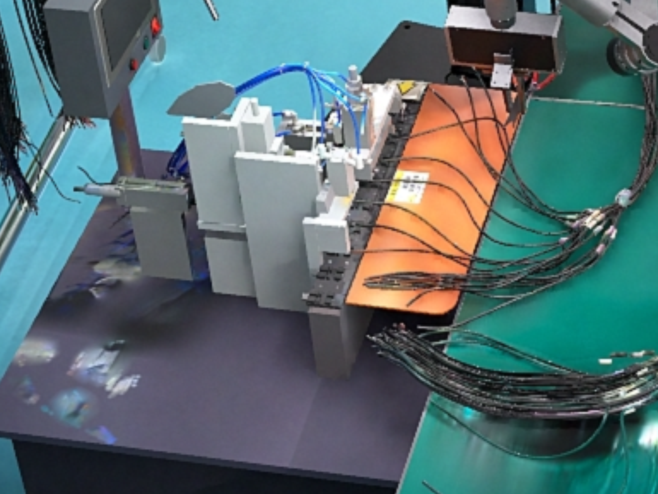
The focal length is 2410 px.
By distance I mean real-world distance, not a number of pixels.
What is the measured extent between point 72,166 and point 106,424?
1393 millimetres

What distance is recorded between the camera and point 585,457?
304.5cm

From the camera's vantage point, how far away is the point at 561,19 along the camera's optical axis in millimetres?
3320

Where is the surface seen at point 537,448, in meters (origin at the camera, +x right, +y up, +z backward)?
(0.265, -0.256, -3.065)

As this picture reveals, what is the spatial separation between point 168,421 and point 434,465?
1.467 ft

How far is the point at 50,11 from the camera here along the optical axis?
11.032 ft

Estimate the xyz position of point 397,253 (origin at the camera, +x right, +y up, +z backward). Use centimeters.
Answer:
(9.5, -0.9, -335.2)

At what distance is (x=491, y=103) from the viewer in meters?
3.583

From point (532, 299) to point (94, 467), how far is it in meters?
0.658

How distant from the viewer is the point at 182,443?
10.805ft

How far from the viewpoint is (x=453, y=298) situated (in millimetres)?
3273

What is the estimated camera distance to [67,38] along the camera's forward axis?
3386mm

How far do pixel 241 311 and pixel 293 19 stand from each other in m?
1.578

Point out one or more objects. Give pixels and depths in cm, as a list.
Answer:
- flat orange board (359,293): 329.7 cm

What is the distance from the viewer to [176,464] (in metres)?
3.332
